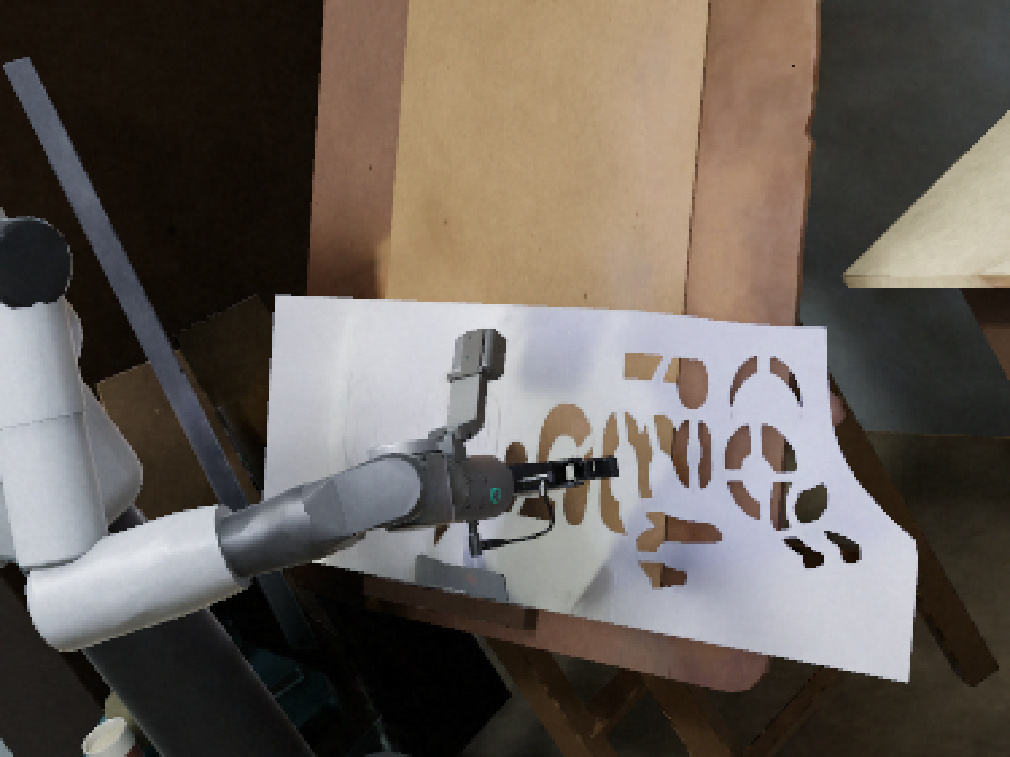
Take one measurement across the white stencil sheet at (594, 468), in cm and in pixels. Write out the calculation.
Actual span ≈ 30.6 cm
Edges: (581, 616), (608, 310)
Span in pixels = √((608 - 581)² + (616 - 310)²) = 307 px
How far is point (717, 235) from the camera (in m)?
2.513
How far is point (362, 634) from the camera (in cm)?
343.1
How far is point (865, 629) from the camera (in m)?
2.340
